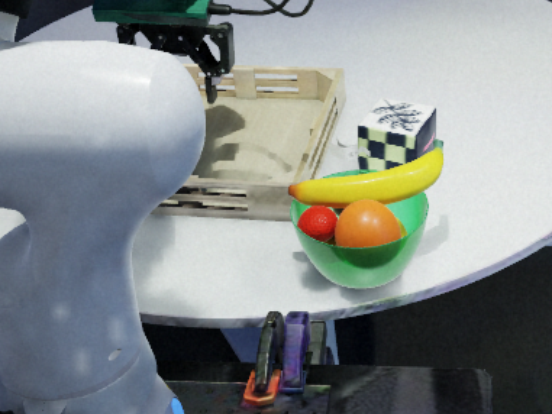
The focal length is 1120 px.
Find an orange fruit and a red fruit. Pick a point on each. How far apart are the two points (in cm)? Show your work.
Orange fruit: pixel (368, 220), depth ≈ 116.9 cm
Red fruit: pixel (316, 216), depth ≈ 119.5 cm
Gap across the image ≈ 5.5 cm
Depth gap = 119.5 − 116.9 = 2.6 cm
Distance = √(gap across the image² + depth gap²) = √(5.5² + 2.6²) = 6.1 cm
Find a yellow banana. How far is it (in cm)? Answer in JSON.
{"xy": [397, 186], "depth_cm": 121.2}
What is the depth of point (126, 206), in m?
0.710
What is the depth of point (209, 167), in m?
1.464
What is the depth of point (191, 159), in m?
0.715
